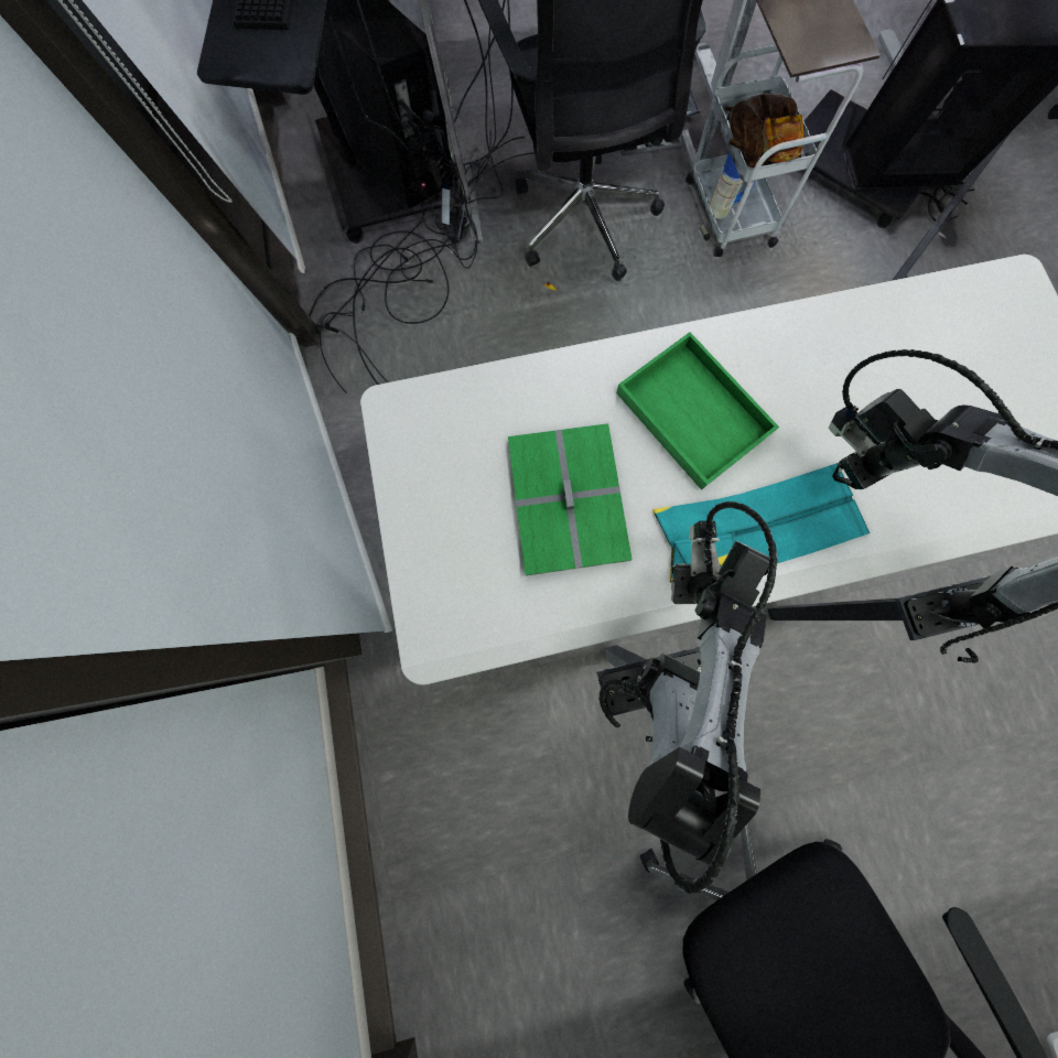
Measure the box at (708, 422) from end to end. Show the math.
True size: about 28.7 cm
Opposite edges: (652, 358), (740, 458)
Size in pixels = sqrt((740 - 652)^2 + (458 - 358)^2) = 133 px
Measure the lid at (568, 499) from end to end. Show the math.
True size: about 29.9 cm
Opposite edges: (559, 429), (578, 568)
Size in pixels = sqrt((578 - 559)^2 + (568 - 429)^2) = 140 px
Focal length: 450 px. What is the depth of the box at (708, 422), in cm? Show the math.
Distance = focal length * true size / size in pixels = 450 * 28.7 / 133 = 97.1 cm
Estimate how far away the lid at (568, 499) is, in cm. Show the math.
Distance = focal length * true size / size in pixels = 450 * 29.9 / 140 = 96.1 cm
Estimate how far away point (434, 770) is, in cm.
155.9
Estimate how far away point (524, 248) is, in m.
1.973
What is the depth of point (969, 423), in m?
0.641
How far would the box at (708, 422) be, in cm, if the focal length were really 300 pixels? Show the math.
Distance = focal length * true size / size in pixels = 300 * 28.7 / 133 = 64.7 cm
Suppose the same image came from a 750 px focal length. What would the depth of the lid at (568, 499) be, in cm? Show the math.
Distance = focal length * true size / size in pixels = 750 * 29.9 / 140 = 160.2 cm
